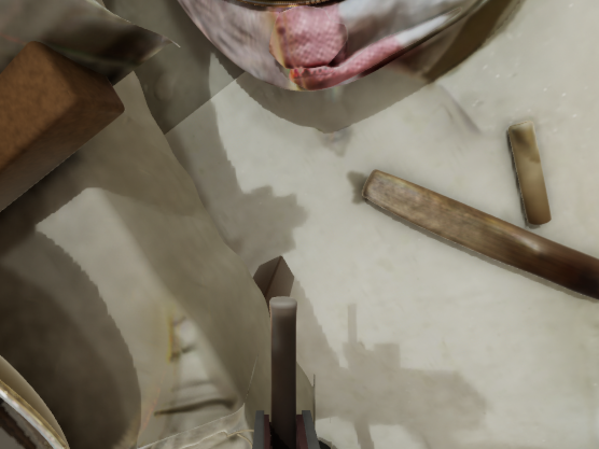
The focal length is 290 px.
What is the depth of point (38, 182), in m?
0.149
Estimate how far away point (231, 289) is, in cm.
19.8
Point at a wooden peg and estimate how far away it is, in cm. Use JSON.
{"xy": [524, 130], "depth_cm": 30.1}
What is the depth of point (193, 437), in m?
0.157
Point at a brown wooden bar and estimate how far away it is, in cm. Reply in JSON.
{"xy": [400, 196], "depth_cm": 33.2}
